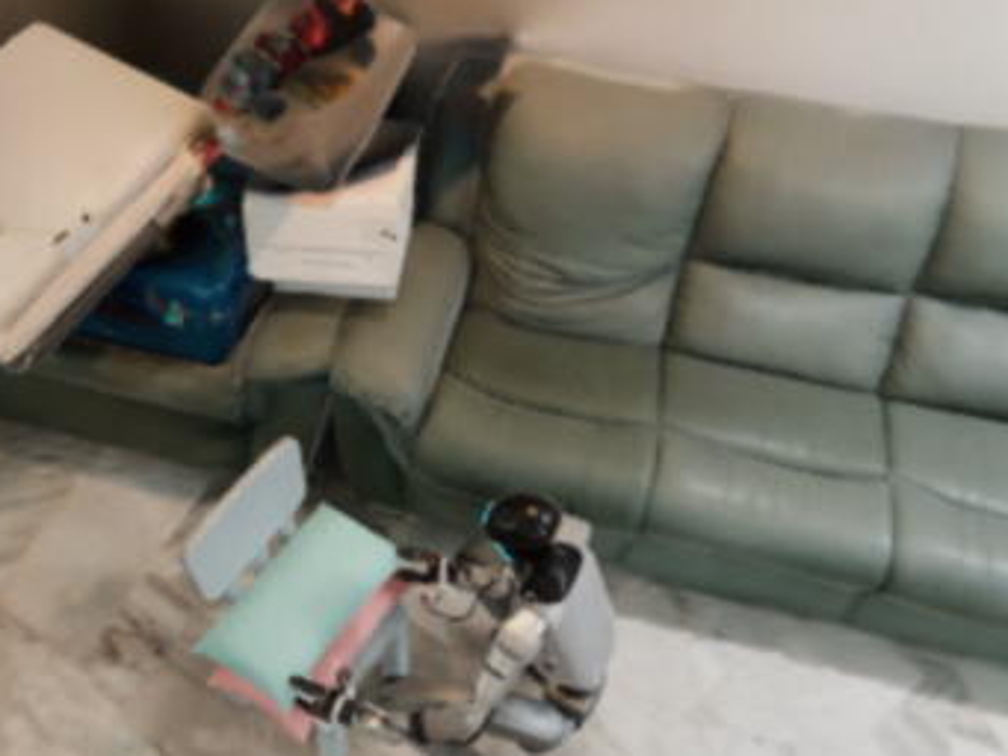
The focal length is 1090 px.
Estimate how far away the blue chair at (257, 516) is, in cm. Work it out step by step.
Real span ≈ 35.9 cm
Edge pixels: (194, 587), (301, 469)
Apparent span = sqrt((301 - 194)^2 + (587 - 469)^2) = 159 px
Depth = focal length * real span / apparent span = 1090 * 35.9 / 159 = 246.1 cm
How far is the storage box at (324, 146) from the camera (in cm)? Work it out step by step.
Real span ≈ 47.8 cm
Edge pixels: (219, 137), (416, 154)
Apparent span = sqrt((416 - 219)^2 + (154 - 137)^2) = 198 px
Depth = focal length * real span / apparent span = 1090 * 47.8 / 198 = 263.1 cm
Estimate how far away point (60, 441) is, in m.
3.152
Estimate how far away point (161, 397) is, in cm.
278.6
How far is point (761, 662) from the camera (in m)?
2.721
